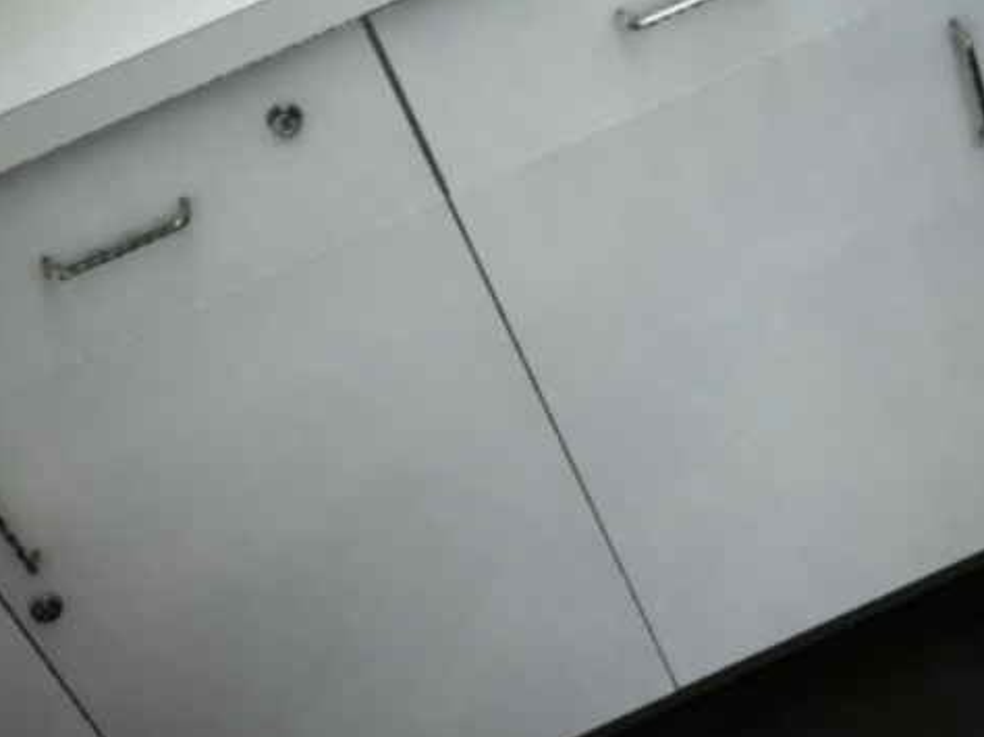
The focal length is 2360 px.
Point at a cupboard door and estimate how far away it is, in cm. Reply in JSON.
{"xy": [326, 459], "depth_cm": 178.0}
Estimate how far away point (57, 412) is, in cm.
168.4
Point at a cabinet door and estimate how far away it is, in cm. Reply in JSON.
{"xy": [748, 412], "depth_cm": 188.2}
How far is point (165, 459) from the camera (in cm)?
173.5
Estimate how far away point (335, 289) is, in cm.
169.8
